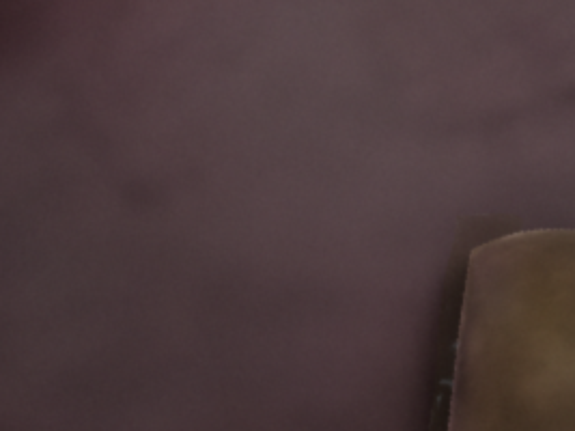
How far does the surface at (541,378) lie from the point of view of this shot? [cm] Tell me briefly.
That's 13.3 centimeters.
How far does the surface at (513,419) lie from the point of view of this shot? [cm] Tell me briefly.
That's 13.1 centimeters.
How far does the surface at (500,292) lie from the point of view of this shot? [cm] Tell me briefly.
That's 14.9 centimeters.
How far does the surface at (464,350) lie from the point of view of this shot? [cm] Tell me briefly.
That's 14.6 centimeters.
